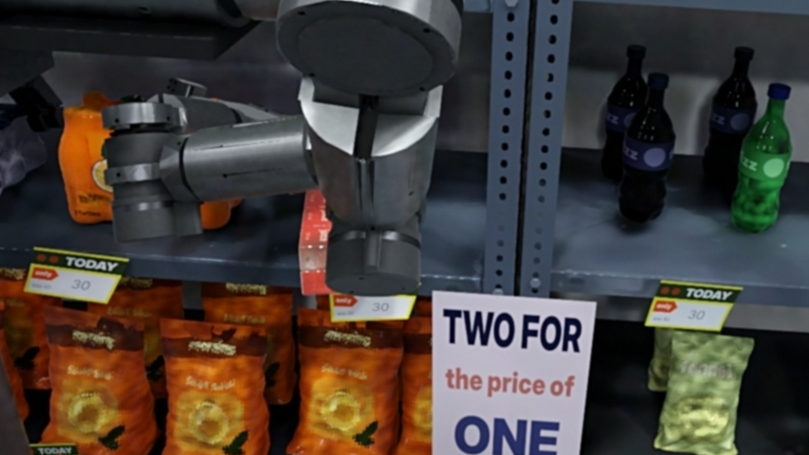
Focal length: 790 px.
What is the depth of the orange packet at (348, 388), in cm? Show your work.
Physical size ≈ 15.2 cm
Edges: (299, 385), (397, 392)
Apparent size = √((397 − 299)² + (392 − 385)²) = 98 px
Distance = focal length × physical size ÷ apparent size = 790 × 15.2 ÷ 98 = 122.5 cm
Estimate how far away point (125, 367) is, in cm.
116.7
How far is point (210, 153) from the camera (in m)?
0.672
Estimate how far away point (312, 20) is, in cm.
38.0
